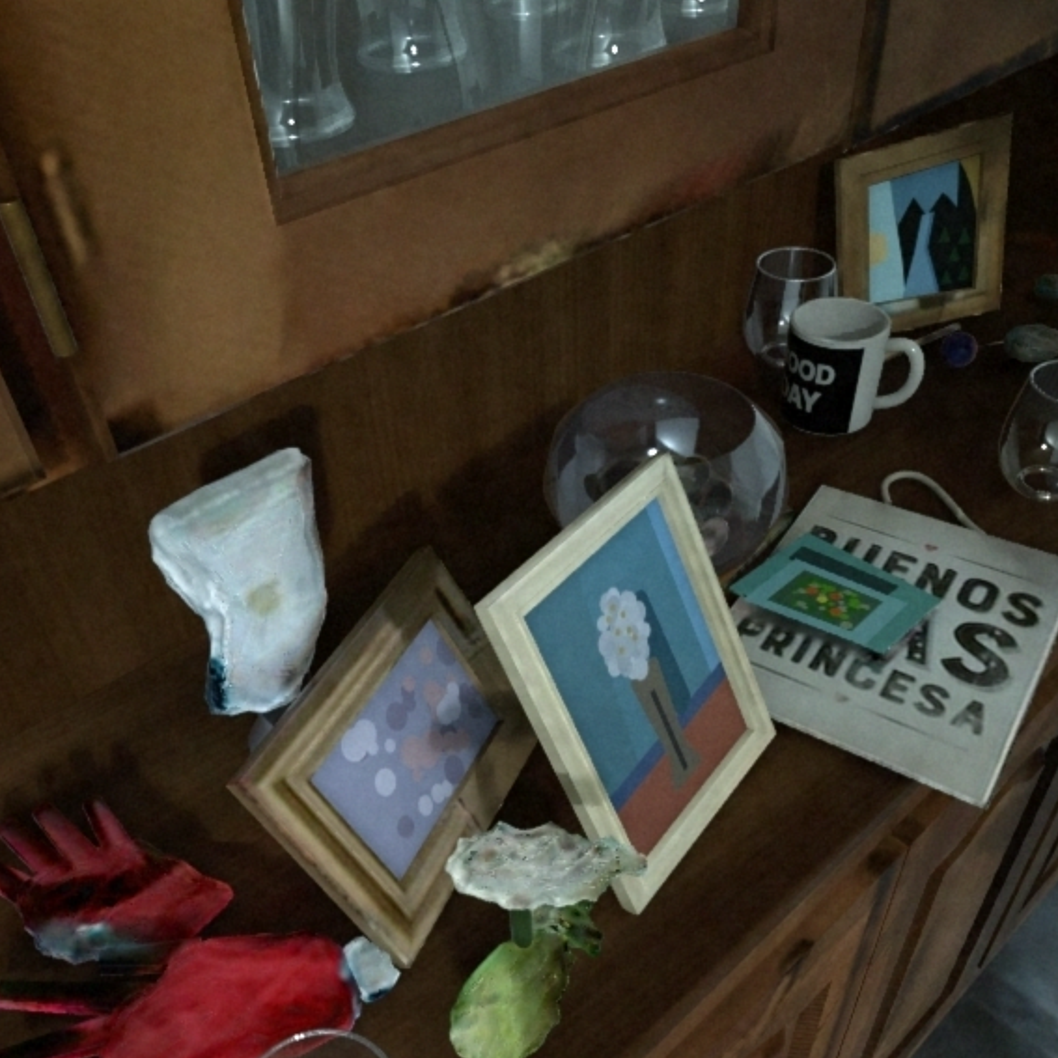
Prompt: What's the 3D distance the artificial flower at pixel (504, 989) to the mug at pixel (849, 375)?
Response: About 58.3 centimetres.

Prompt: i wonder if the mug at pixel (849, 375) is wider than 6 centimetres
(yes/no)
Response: Yes.

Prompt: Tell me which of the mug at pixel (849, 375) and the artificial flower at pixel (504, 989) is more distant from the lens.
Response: The mug.

